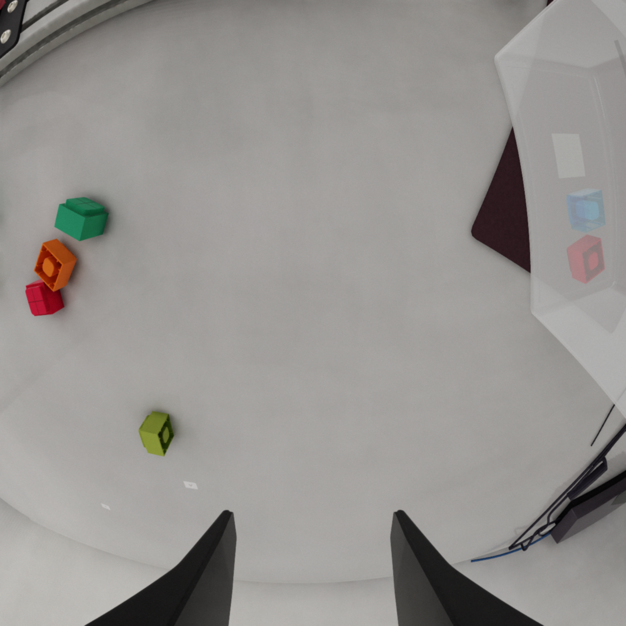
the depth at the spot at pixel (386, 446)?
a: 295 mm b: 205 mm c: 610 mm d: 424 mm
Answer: a
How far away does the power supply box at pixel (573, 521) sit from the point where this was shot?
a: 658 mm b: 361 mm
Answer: b
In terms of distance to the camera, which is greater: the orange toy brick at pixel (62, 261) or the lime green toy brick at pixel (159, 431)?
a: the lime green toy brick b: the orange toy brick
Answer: a
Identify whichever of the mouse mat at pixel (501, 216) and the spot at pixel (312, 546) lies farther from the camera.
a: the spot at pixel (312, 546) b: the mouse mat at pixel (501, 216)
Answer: a
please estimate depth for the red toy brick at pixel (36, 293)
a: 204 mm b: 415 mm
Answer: a
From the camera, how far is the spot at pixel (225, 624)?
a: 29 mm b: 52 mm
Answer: b
